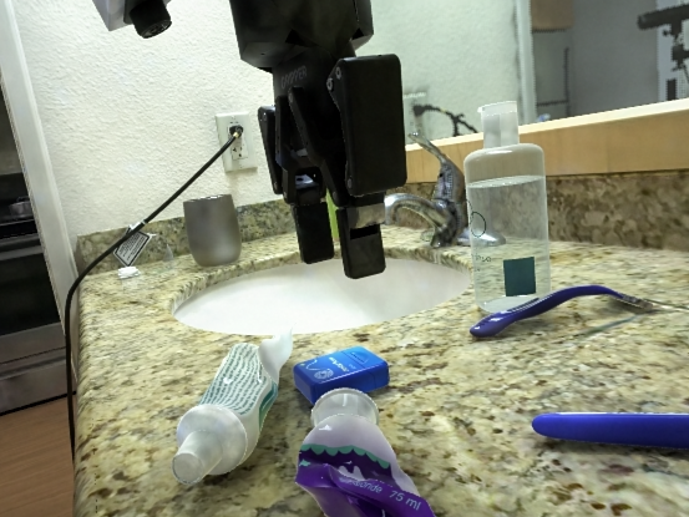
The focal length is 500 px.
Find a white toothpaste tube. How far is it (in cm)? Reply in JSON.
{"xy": [242, 401], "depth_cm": 24.8}
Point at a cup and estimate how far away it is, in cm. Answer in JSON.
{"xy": [218, 241], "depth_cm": 78.6}
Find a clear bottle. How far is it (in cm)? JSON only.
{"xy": [516, 253], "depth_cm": 37.2}
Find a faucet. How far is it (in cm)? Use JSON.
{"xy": [450, 192], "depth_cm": 68.1}
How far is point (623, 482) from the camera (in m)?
0.20
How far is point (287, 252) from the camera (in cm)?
84.3
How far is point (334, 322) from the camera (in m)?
0.82
